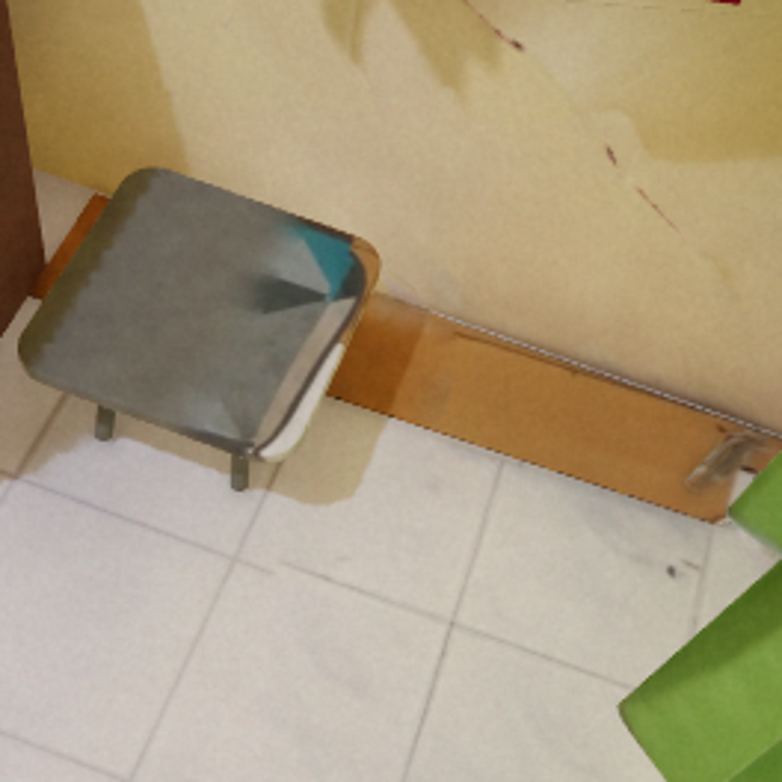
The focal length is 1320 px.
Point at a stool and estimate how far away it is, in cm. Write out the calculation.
Position in the image: (167, 288)
Edges: (68, 263), (328, 385)
Apparent size = √((328 − 68)² + (385 − 263)²) = 287 px
Physical size ≈ 38.0 cm
Distance = focal length × physical size ÷ apparent size = 1320 × 38.0 ÷ 287 = 174.8 cm
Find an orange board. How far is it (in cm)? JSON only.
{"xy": [430, 365], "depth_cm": 193.9}
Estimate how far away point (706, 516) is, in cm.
185.9
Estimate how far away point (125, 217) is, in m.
1.776
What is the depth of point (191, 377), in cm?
164.8
